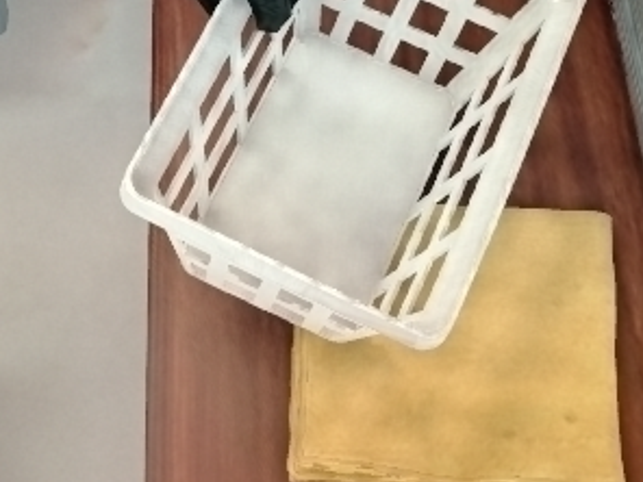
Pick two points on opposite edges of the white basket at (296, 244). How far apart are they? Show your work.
True span ≈ 10.5 cm
Edges: (198, 40), (516, 178)
Span in pixels = √((516 - 198)² + (178 - 40)²) = 347 px
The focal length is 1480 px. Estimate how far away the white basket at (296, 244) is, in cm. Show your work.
Distance = focal length × true span / span in pixels = 1480 × 10.5 / 347 = 44.8 cm
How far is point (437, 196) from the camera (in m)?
0.478
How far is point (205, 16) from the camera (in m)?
0.573
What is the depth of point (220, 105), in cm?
46.8
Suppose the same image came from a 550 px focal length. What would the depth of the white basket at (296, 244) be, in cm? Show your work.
Distance = focal length × true span / span in pixels = 550 × 10.5 / 347 = 16.6 cm
